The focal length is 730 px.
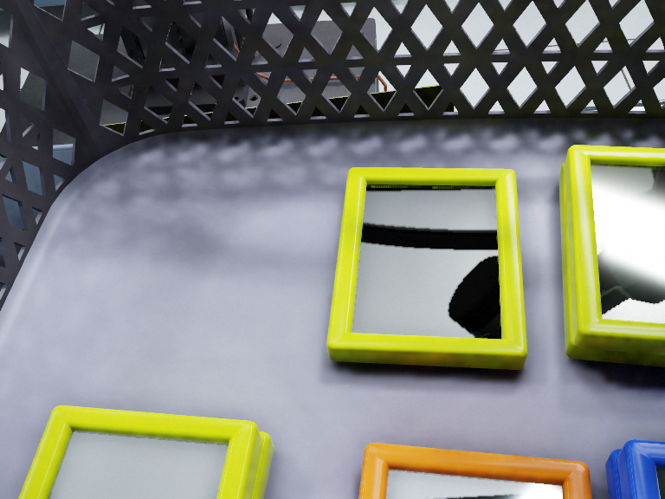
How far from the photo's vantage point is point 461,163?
191mm

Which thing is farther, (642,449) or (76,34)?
(76,34)

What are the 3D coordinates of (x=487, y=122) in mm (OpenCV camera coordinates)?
(41, -34, 197)

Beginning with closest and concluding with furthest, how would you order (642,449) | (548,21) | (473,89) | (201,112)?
(642,449)
(548,21)
(201,112)
(473,89)

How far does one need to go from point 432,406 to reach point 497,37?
9.2cm

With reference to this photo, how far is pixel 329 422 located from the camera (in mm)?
150

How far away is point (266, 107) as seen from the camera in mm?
199

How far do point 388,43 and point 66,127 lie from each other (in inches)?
3.38

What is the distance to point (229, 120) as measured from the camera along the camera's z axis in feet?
0.684

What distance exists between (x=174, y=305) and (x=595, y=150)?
10.5cm

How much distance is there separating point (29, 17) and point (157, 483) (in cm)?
11.2

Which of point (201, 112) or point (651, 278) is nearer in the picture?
point (651, 278)

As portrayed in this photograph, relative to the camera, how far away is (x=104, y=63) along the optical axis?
0.188 meters

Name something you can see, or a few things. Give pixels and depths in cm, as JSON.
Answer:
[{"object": "small yellow mirror", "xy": [435, 229], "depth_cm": 17.2}]

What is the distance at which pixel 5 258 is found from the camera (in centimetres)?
17.6

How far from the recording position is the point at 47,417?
0.157 meters

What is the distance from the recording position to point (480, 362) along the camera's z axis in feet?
0.497

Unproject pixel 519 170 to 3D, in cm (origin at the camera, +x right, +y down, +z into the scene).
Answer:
(4.8, -2.0, 18.8)
